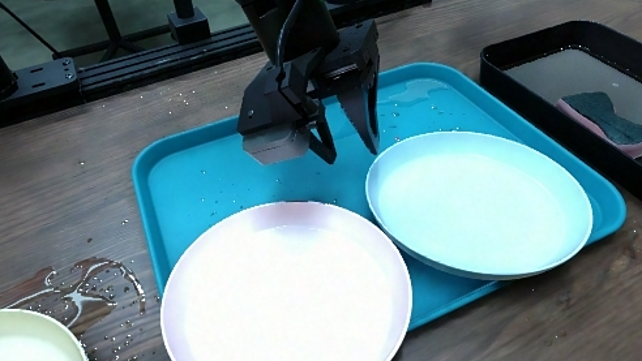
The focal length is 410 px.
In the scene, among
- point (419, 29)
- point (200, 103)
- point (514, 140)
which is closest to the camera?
point (514, 140)

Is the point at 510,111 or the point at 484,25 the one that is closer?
the point at 510,111

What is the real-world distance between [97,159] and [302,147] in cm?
29.8

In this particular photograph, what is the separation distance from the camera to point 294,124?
270 millimetres

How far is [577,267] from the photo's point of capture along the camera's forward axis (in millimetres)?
358

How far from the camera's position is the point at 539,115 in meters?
0.471

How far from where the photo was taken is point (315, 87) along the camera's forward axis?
12.21 inches

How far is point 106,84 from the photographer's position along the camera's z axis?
526mm

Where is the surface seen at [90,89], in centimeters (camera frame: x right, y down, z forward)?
(-29.8, -11.8, 52.0)

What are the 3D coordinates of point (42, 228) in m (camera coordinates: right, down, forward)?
(-0.272, 0.047, 0.386)

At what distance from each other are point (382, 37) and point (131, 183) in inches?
16.60

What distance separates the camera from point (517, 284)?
347 millimetres

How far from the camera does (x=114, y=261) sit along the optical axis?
1.181 ft

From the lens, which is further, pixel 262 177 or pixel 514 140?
pixel 514 140

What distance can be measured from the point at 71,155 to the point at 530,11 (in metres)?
0.699

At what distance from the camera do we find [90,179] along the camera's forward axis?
17.01 inches

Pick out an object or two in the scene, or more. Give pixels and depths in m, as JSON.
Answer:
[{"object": "light blue plate", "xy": [517, 230], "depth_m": 0.360}, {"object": "pale pink plate", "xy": [338, 296], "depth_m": 0.316}]

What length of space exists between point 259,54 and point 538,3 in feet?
1.523
